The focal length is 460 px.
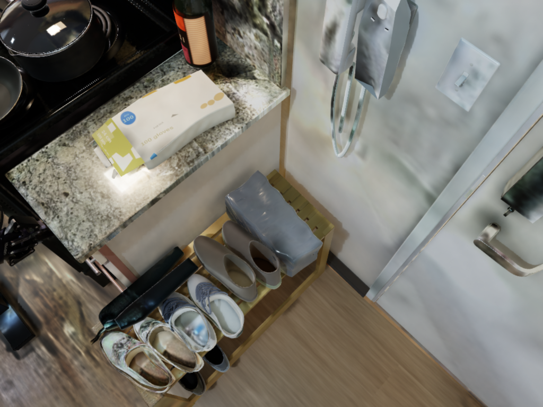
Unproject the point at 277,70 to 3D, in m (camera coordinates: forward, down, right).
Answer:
(1.068, -0.309, 0.014)

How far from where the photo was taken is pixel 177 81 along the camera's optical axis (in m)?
1.057

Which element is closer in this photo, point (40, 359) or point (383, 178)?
point (383, 178)

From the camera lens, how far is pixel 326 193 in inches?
56.15

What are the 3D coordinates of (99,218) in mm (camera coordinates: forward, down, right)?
(968, 31, -362)

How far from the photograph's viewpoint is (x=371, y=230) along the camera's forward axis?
1.356m

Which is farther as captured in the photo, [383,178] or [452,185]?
[383,178]

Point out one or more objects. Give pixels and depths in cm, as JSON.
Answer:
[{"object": "taupe shoe", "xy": [212, 254], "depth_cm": 123.7}, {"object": "pale shoe", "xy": [131, 363], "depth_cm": 121.1}, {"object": "silver-grey package", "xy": [278, 226], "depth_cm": 123.0}, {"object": "black umbrella", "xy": [157, 298], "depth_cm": 121.7}]

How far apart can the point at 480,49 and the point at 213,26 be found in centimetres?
60.9

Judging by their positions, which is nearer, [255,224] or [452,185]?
[452,185]

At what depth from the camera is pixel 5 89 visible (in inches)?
40.22

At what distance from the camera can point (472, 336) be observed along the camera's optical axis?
4.318ft

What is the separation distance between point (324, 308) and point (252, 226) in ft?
2.153

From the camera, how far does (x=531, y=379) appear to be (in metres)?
1.222

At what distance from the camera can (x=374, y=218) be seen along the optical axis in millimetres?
1292

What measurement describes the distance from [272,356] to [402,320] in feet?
1.596

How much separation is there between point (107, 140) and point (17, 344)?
1.028 metres

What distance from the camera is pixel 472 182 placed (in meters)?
0.877
